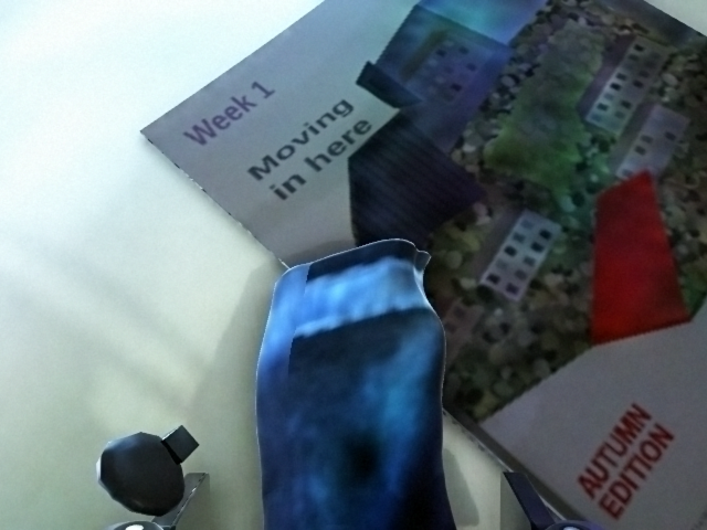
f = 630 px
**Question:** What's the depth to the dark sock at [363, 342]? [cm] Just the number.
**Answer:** 19.1

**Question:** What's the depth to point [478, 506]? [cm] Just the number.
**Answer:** 20.3

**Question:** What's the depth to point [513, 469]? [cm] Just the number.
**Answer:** 20.5

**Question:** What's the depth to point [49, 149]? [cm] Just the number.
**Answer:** 26.9

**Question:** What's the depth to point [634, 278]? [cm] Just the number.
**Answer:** 23.6

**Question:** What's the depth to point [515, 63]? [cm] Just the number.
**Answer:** 28.5

